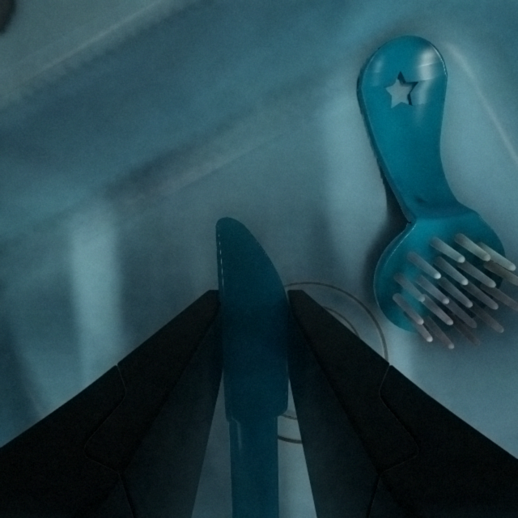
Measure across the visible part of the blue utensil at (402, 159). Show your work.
Physical size ≈ 9.1 cm
Endpoints: (368, 59), (463, 335)
Size in pixels = √((463 - 368)² + (335 - 59)²) = 292 px
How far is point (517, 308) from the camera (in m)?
0.084
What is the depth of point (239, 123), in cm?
10.3
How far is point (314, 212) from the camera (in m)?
0.110
